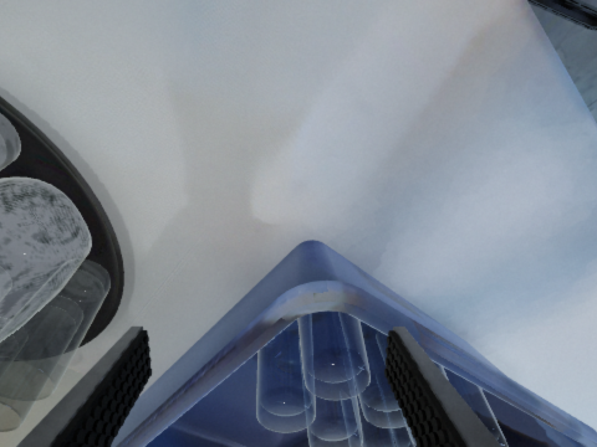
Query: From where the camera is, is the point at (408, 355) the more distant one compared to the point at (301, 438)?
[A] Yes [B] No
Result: [B]
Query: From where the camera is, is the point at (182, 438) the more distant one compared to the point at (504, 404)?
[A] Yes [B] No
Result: [A]
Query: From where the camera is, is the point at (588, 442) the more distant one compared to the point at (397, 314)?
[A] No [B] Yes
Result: [B]
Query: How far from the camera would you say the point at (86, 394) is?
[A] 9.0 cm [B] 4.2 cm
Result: [A]
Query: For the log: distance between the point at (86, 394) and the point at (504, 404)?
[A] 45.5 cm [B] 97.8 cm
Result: [A]
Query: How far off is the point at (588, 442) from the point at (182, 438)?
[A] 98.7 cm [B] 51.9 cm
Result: [B]
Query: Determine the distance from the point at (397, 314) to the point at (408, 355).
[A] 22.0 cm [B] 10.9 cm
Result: [B]
